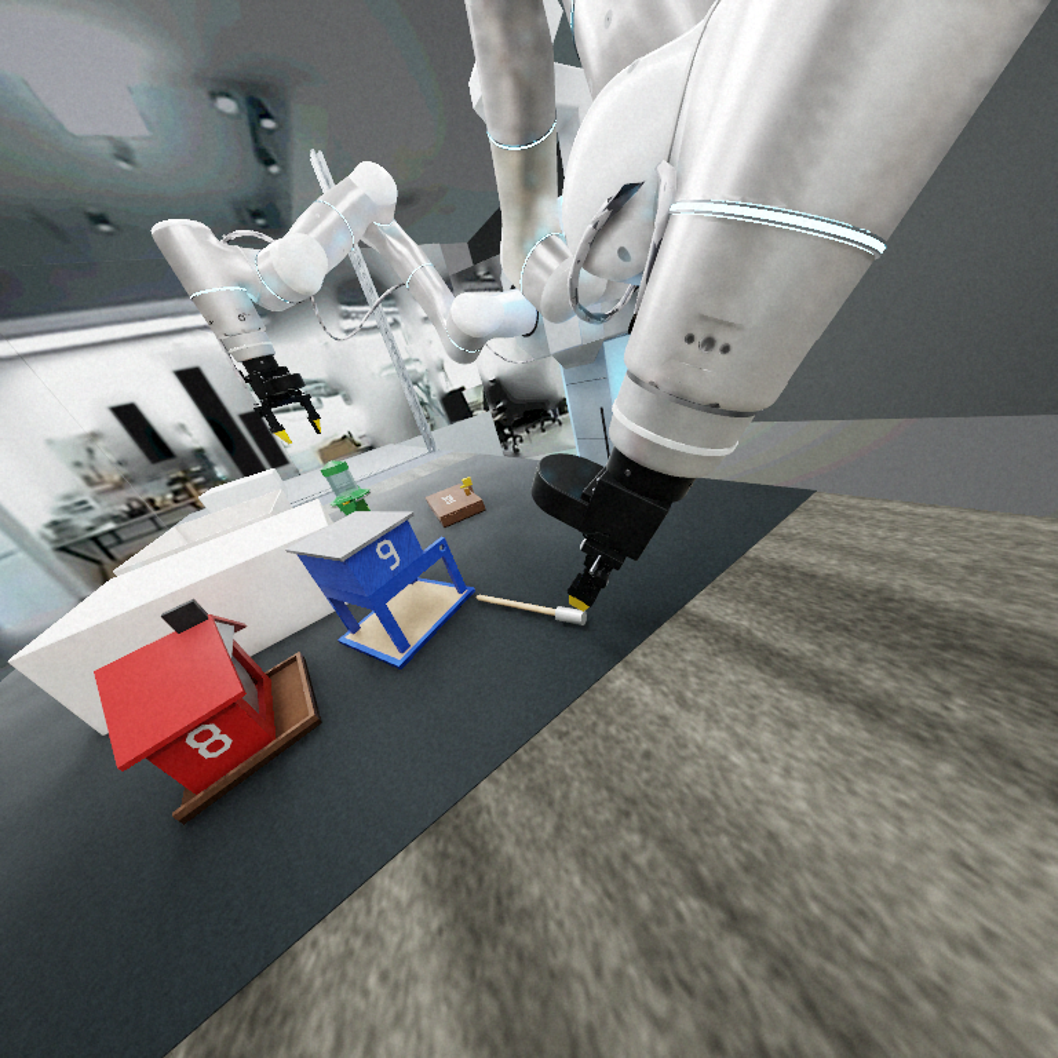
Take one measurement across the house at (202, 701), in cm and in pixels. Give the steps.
Real size ≈ 16.5 cm
Edge pixels: (157, 640), (254, 772)
Size in pixels = sqrt((254 - 157)^2 + (772 - 640)^2) = 164 px
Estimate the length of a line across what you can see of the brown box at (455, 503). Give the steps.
Real size ≈ 11.6 cm
Edge pixels: (435, 513), (475, 494)
Size in pixels = sqrt((475 - 435)^2 + (513 - 494)^2) = 44 px
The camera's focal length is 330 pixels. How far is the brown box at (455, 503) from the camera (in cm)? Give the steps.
Distance = focal length * real size / size in pixels = 330 * 11.6 / 44 = 87.0 cm
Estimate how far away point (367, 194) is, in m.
0.823
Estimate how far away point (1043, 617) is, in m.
0.274
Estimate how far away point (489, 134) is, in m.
0.474
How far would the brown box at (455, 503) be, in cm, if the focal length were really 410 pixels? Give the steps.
Distance = focal length * real size / size in pixels = 410 * 11.6 / 44 = 108.1 cm
